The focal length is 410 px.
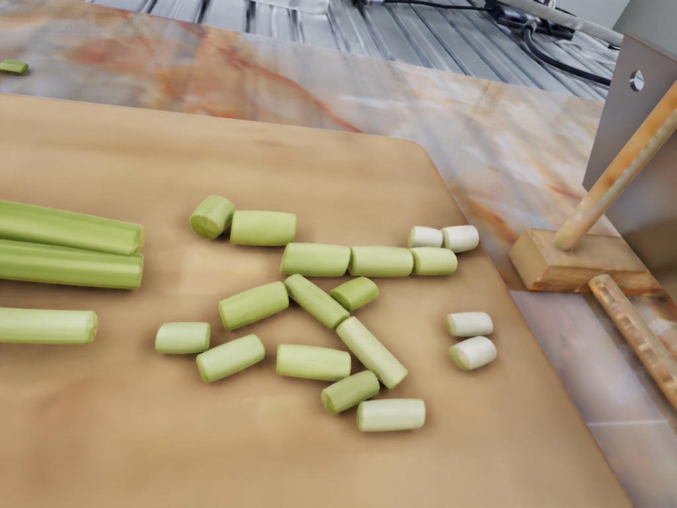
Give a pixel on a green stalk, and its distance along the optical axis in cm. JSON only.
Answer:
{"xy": [127, 270], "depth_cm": 10.9}

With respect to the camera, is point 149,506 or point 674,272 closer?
point 149,506

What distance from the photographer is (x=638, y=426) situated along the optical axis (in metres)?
0.15

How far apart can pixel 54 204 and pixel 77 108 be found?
0.06m

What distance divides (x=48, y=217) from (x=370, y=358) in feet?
0.30

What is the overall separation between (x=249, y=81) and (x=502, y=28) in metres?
0.43

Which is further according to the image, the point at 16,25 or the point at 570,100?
the point at 570,100

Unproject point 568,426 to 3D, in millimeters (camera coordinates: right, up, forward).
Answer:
(66, -49, 118)

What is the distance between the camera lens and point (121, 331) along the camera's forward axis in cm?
10.8

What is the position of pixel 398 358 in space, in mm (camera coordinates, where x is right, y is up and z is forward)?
(18, -31, 121)

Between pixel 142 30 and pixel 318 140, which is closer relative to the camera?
pixel 318 140

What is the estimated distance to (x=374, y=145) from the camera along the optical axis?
20.8 cm

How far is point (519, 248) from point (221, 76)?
8.23 inches

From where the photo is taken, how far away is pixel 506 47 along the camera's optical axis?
482mm

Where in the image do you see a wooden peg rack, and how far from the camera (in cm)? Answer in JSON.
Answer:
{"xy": [566, 260], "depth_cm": 17.5}

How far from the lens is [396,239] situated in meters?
0.16

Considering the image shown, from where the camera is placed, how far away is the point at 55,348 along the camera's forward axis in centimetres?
10.1

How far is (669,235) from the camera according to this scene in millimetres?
166

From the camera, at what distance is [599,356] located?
0.17 metres
